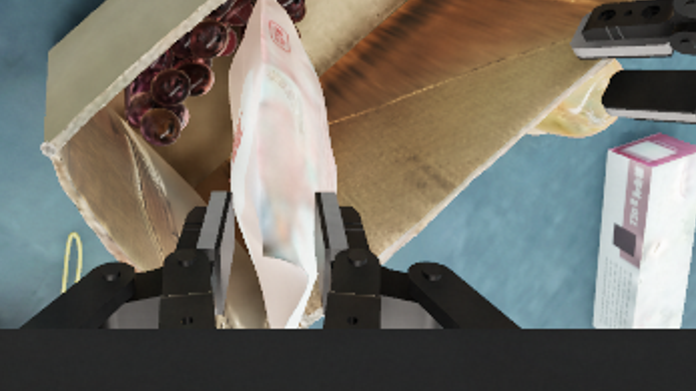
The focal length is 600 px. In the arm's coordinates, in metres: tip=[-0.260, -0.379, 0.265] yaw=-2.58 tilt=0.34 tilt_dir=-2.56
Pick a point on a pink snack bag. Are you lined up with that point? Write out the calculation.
Pink snack bag: at (291, 127)
Going straight down, the gripper lands at: (176, 80)
Offset right in the image ≈ 0.021 m
Offset up in the image ≈ 0.018 m (measured parallel to the ground, though from here the point appears below the landing spot)
Image right, in the arm's axes = (cos(yaw), sin(yaw)) = (cos(-2.58), sin(-2.58)) = (-0.846, -0.533)
Image up, in the arm's axes = (-sin(yaw), cos(yaw)) = (0.533, -0.846)
Move = offset right × image right + offset up × image up = 0.021 × (-0.846, -0.533) + 0.018 × (0.533, -0.846) = (-0.008, -0.026) m
Target = tip + move = (-0.260, -0.379) + (-0.008, -0.026) = (-0.268, -0.405) m
Distance to move = √((-0.008)² + (-0.026)²) = 0.027 m
Lined up (within 0.02 m)? 0.027 ≥ 0.02, so no
